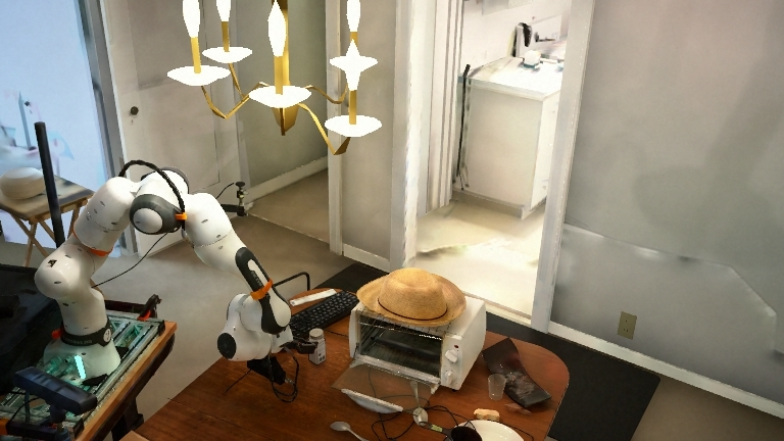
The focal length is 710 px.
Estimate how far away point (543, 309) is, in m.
3.72
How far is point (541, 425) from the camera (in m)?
2.00
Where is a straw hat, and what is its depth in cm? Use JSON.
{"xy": [394, 298], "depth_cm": 205.6}
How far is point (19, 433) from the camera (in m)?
1.40
